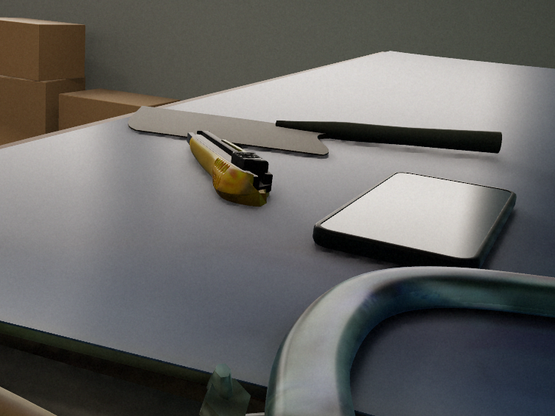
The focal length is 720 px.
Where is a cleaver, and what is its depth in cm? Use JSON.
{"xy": [163, 118], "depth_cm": 62.0}
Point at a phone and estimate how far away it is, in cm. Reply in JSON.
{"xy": [422, 208], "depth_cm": 38.7}
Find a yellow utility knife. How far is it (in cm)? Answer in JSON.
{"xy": [247, 169], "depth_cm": 41.5}
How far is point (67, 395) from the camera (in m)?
0.23
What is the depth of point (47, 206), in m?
0.36
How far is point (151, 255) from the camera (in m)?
0.31
